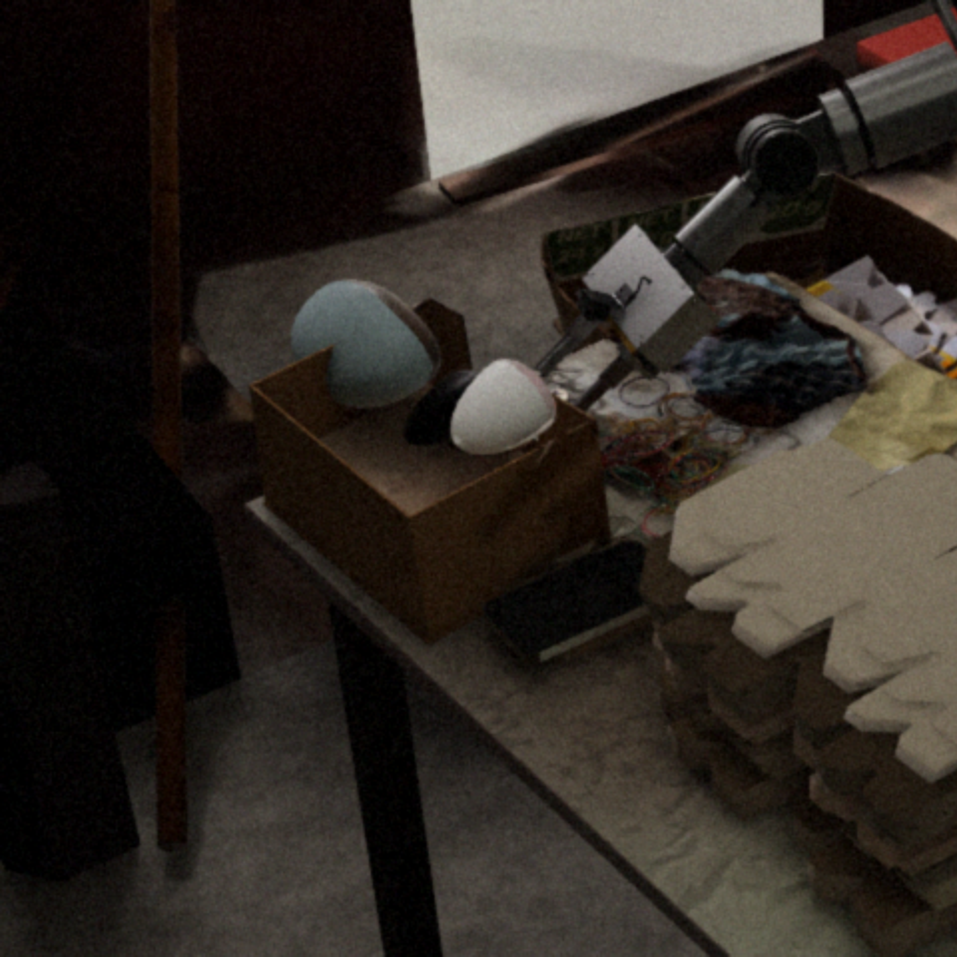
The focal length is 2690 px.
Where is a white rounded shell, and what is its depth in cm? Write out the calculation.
Position in the image: (521, 399)
Edges: (464, 450), (538, 376)
Span in pixels = √((538 - 464)² + (450 - 376)²) = 105 px
Actual span ≈ 9.1 cm
Depth = focal length · actual span / span in pixels = 2690 · 9.1 / 105 = 233.1 cm
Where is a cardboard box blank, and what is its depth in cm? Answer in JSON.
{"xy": [906, 541], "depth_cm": 210.8}
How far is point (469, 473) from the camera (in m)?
2.376
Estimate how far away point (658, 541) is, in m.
2.140
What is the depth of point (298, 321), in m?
2.496
